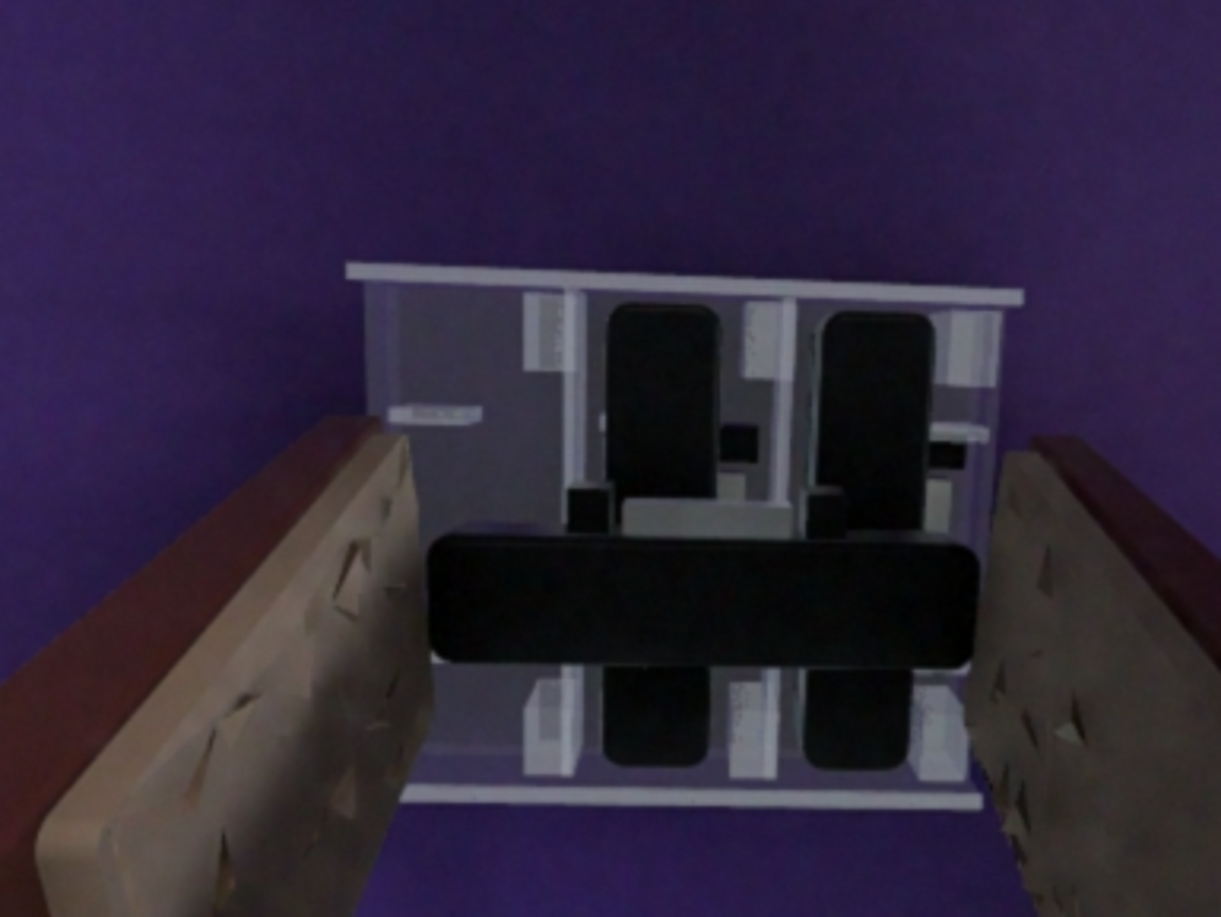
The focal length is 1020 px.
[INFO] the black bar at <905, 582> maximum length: 3.9 cm
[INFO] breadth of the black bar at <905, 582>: 1.2 cm
